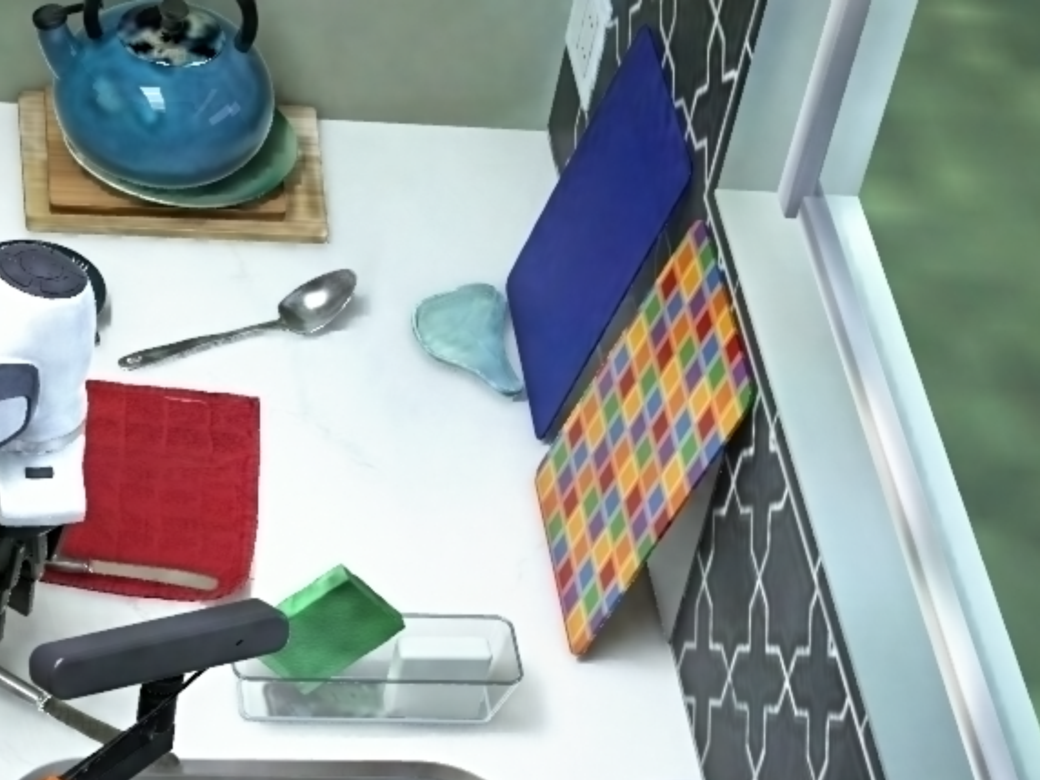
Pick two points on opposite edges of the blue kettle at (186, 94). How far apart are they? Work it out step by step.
Actual span: about 20.3 cm
Opposite edges: (53, 94), (274, 94)
Span in pixels = 274 - 53 = 221 px
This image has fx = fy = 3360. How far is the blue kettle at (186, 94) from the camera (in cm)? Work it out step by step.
Depth = focal length * actual span / span in pixels = 3360 * 20.3 / 221 = 308.6 cm
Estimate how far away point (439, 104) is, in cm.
328.7
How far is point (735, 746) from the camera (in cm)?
261.7
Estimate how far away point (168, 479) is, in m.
2.86
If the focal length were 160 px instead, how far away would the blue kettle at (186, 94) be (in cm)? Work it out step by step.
Depth = focal length * actual span / span in pixels = 160 * 20.3 / 221 = 14.7 cm
